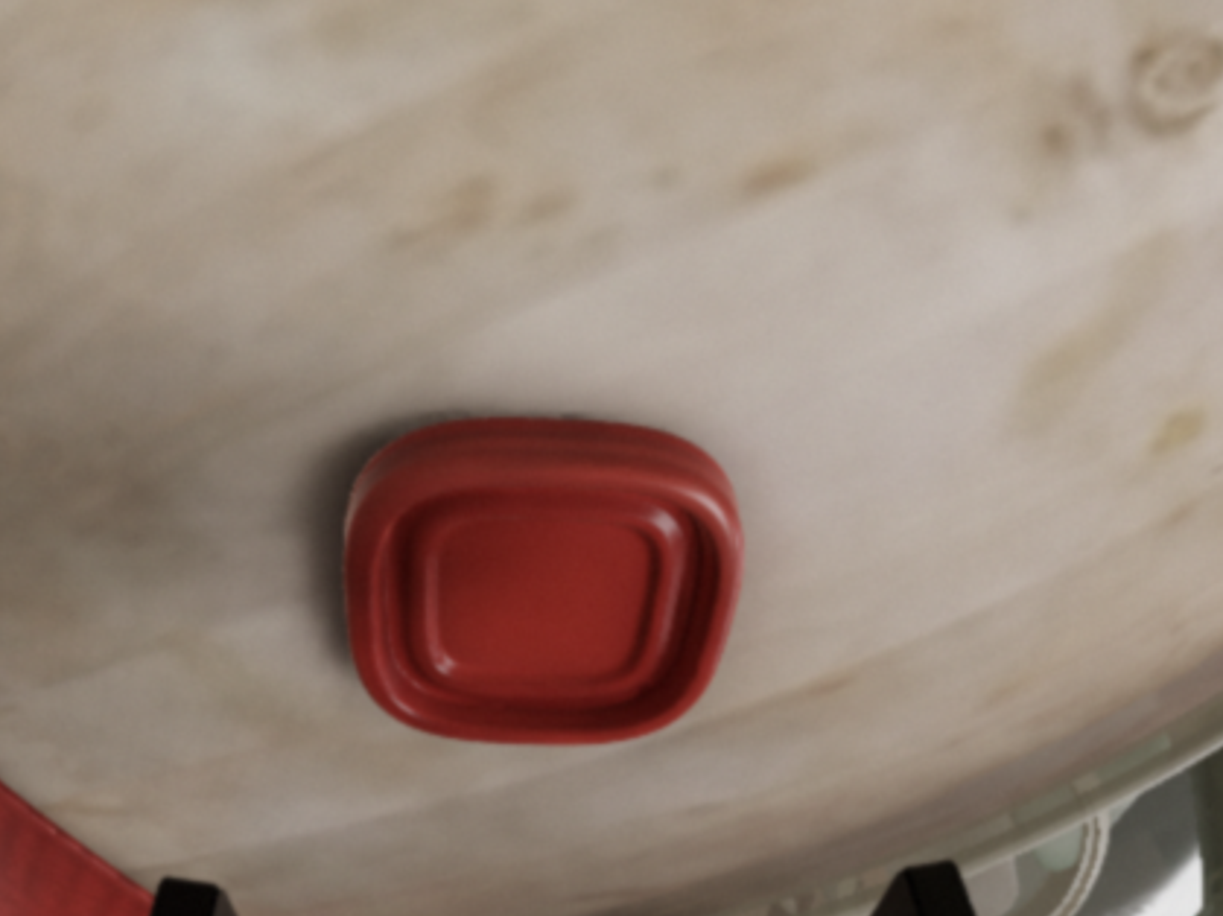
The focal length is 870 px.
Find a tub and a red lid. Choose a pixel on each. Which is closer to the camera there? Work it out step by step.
Tub: at (1078, 879), depth ≈ 24.8 cm
Red lid: at (599, 602), depth ≈ 14.7 cm
Comparison: 14.7 < 24.8
Closer: red lid
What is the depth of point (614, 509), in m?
0.135
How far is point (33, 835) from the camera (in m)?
0.196
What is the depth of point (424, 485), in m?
0.128
